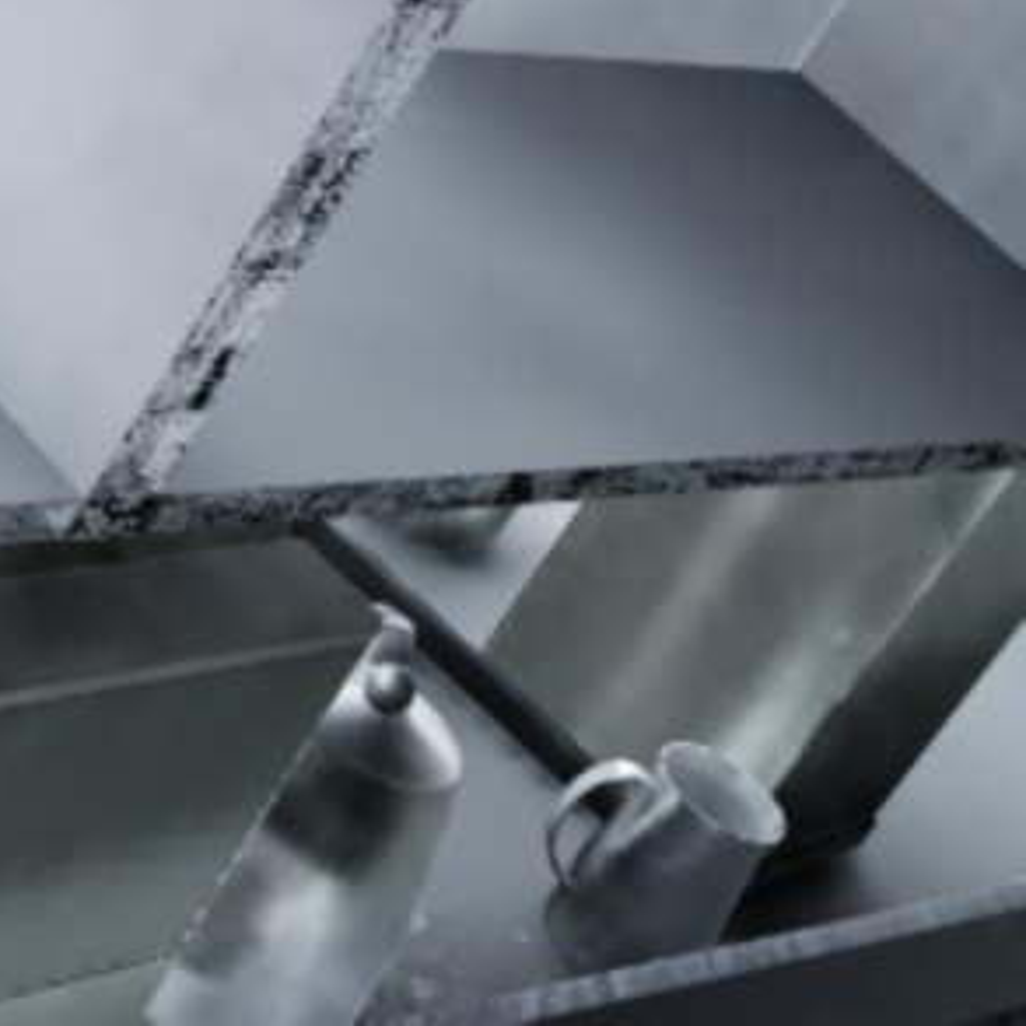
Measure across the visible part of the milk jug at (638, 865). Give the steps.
True size ≈ 14.6 cm
Opposite edges: (569, 969), (713, 753)
Size in pixels = sqrt((713 - 569)^2 + (969 - 753)^2) = 260 px
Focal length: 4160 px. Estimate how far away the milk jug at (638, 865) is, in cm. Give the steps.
Depth = focal length * true size / size in pixels = 4160 * 14.6 / 260 = 233.6 cm
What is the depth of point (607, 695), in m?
2.449
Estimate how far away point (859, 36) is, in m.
2.185
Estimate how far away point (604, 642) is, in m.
2.447
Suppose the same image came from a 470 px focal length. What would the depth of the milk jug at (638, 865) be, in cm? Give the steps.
Depth = focal length * true size / size in pixels = 470 * 14.6 / 260 = 26.4 cm
